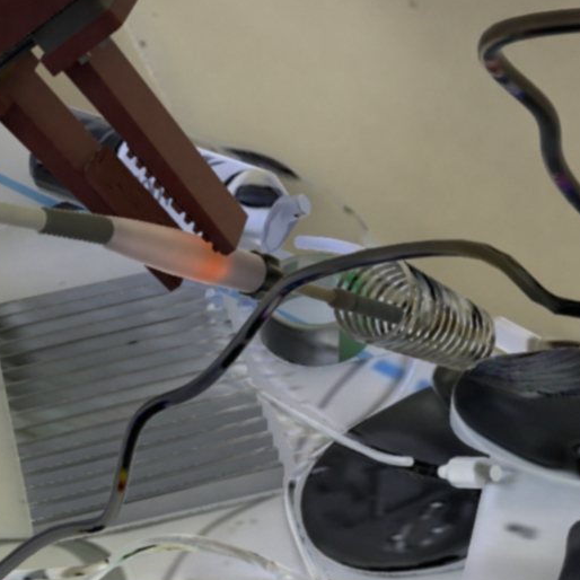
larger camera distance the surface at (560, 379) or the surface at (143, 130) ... The surface at (560, 379)
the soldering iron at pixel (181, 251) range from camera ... 541 mm
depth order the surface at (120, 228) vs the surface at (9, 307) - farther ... The surface at (9, 307)
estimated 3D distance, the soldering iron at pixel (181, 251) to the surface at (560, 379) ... 183 mm
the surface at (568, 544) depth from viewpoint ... 612 mm
